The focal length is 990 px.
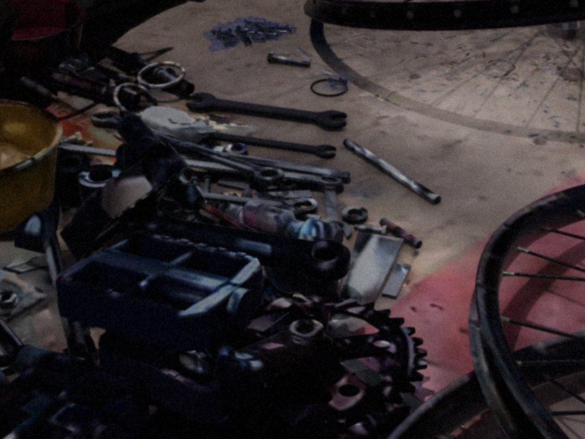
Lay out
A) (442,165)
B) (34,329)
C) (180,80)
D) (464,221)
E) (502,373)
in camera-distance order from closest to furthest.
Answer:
(502,373) < (34,329) < (464,221) < (442,165) < (180,80)

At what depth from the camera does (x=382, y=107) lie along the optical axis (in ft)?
3.17

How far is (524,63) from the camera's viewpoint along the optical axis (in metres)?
1.04

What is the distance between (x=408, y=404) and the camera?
2.043ft

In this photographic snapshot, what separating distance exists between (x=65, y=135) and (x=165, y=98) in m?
0.11

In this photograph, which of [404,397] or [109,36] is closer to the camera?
[404,397]

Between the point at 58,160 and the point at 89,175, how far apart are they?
0.04m

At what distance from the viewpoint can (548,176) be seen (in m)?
0.85

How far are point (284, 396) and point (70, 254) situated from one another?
25.1 cm

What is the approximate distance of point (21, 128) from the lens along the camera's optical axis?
83.2cm

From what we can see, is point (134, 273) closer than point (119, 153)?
Yes

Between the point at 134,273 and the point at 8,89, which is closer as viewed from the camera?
the point at 134,273

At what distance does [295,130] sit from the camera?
36.52 inches

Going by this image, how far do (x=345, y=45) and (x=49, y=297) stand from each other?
0.50 m

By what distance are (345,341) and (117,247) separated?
0.506 feet

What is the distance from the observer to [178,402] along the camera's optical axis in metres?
0.53

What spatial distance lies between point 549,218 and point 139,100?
0.44 m

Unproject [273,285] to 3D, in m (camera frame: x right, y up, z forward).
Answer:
(-0.014, -0.049, 0.731)

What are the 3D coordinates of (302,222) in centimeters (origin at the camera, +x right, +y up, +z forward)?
(0.7, -0.2, 75.1)

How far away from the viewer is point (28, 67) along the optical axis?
1.05 meters

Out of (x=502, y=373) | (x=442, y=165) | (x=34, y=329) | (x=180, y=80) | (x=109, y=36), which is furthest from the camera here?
(x=109, y=36)

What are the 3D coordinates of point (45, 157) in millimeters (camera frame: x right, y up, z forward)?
(-192, 48, 768)

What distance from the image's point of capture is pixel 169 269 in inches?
21.53
